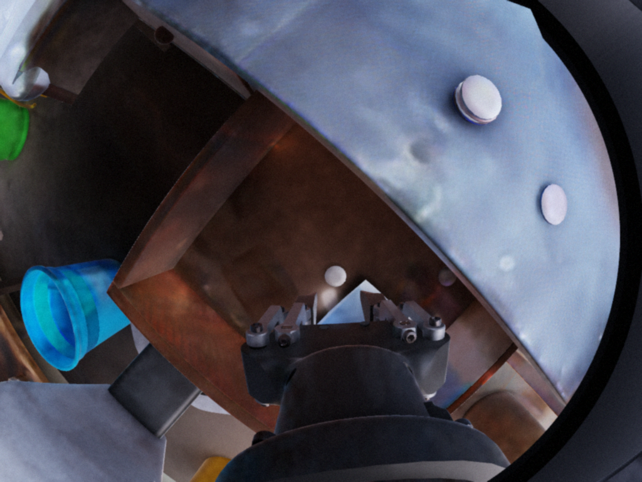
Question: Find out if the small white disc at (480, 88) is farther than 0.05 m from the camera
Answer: Yes.

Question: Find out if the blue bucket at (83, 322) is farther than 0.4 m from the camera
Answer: Yes.

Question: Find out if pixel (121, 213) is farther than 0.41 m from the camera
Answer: Yes.

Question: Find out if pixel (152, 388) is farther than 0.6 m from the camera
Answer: No.

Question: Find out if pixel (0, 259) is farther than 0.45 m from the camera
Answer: Yes.

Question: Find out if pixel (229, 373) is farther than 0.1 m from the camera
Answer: Yes.

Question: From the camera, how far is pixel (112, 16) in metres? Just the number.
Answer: 0.282

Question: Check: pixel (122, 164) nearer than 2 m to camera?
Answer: Yes.

